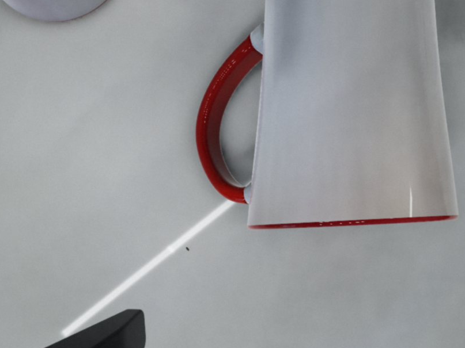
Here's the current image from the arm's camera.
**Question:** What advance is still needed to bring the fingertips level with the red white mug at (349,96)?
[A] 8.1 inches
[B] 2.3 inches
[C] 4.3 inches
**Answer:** B

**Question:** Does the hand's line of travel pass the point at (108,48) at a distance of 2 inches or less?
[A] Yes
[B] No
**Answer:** B

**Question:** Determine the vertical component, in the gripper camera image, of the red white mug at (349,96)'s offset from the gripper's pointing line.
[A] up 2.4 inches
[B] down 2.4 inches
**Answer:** A

